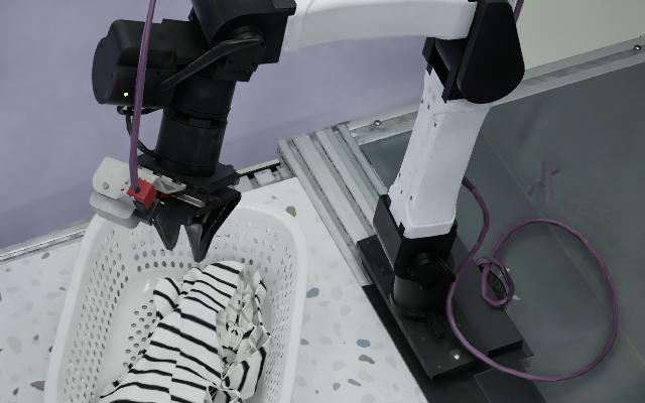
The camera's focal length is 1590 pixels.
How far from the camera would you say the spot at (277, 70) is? 1.84 m.
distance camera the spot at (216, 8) 1.32 m.
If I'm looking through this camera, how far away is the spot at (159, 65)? 1.34 m.
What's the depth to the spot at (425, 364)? 1.68 m.
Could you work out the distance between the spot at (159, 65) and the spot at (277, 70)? 0.51 m.
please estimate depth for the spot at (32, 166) 1.77 m.
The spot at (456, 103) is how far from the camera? 1.48 m.
